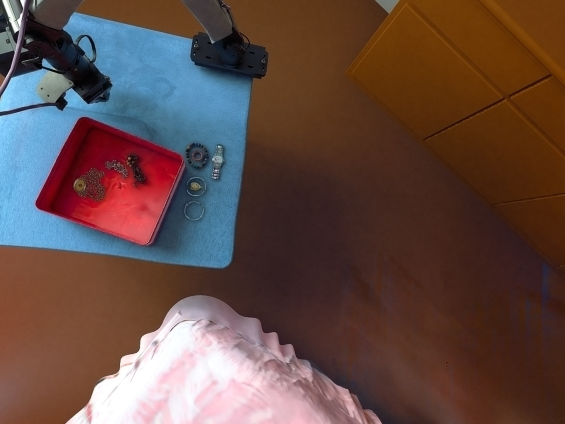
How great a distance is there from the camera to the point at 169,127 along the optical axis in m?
0.847

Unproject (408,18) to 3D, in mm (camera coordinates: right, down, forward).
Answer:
(426, -652, 1086)

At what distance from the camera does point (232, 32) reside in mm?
707

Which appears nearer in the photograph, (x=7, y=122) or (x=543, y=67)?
(x=7, y=122)

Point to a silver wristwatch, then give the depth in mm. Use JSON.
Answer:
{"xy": [219, 158], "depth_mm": 860}

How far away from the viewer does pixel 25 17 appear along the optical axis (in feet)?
1.580

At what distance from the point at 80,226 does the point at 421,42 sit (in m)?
1.209

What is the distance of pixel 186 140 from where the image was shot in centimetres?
85.3

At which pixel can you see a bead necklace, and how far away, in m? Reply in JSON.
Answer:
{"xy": [77, 185], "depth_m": 0.771}

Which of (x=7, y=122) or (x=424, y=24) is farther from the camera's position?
(x=424, y=24)

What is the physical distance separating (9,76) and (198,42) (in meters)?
0.467

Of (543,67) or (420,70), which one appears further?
(420,70)

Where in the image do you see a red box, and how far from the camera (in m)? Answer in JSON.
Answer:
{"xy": [152, 201], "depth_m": 0.818}

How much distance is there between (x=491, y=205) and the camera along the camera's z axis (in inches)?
62.77

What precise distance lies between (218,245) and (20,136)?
535mm

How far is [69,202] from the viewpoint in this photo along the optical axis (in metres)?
0.776

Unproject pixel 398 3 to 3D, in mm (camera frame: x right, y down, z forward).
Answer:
(389, -700, 1082)

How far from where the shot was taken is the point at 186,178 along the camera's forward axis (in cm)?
84.3

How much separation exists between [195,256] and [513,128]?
1.181 meters

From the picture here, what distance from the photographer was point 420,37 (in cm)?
111.3
